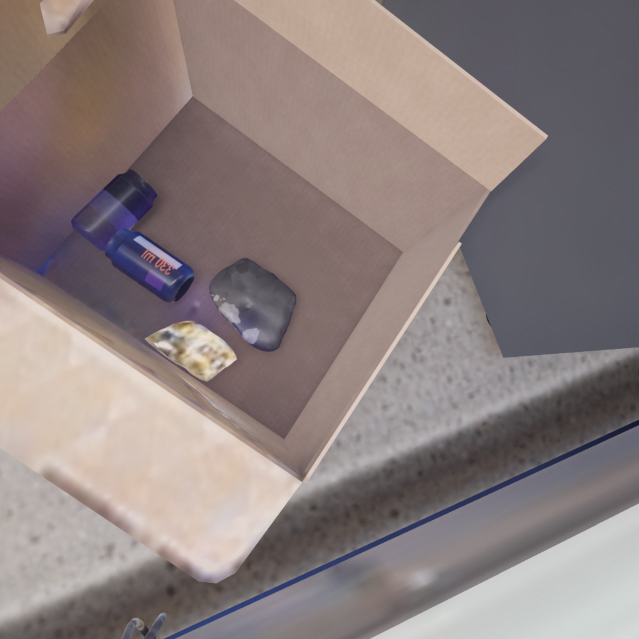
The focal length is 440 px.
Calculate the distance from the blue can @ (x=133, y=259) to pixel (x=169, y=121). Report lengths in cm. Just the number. 26.4
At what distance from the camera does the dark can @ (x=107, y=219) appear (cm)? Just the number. 65.0
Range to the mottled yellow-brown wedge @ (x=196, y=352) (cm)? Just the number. 62.4
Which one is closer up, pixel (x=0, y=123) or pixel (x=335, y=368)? pixel (x=0, y=123)
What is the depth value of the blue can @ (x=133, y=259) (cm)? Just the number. 64.6
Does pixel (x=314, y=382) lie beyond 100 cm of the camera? no
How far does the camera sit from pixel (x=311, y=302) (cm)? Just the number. 74.3
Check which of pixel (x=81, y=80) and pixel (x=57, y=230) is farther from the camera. pixel (x=57, y=230)
